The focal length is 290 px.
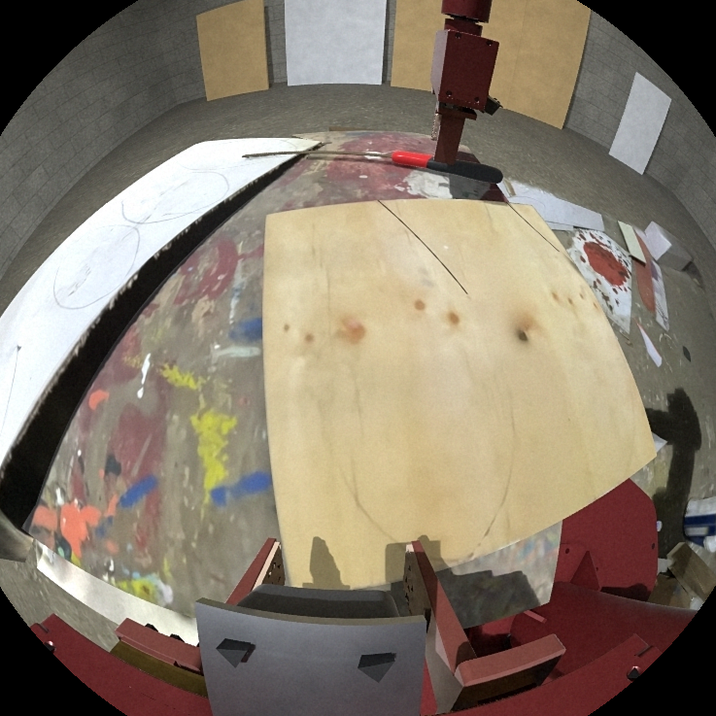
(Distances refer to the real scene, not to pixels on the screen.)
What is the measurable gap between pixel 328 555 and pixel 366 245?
231 millimetres

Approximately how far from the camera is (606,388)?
0.591 feet

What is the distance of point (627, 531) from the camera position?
0.28m

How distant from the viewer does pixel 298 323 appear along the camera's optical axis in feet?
0.66

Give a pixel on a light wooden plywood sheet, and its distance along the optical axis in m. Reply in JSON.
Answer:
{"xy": [446, 397], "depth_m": 0.179}

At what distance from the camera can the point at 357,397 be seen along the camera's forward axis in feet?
0.58

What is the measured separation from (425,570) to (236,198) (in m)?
0.35

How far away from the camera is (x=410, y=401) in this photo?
177 mm

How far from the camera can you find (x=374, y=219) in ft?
0.83

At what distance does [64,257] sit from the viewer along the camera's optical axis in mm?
249

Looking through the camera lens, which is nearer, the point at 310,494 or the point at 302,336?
the point at 310,494

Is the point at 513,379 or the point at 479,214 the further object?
the point at 479,214

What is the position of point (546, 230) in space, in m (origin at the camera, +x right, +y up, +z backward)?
(0.214, 0.146, -0.262)

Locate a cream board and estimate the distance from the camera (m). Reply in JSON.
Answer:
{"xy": [626, 233], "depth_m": 1.005}

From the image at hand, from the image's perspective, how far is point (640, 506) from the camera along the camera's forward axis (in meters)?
0.30

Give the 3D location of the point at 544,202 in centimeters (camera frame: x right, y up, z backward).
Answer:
(87.5, 73.2, -103.6)

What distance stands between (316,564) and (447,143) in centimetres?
37.8

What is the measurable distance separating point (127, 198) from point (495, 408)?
1.858 feet

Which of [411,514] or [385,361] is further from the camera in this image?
[385,361]
